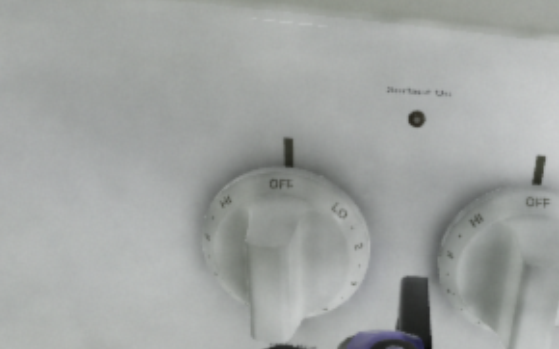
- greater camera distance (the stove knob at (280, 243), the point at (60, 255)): the point at (60, 255)
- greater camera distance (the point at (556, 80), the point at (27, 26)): the point at (27, 26)
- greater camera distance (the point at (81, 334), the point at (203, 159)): the point at (81, 334)
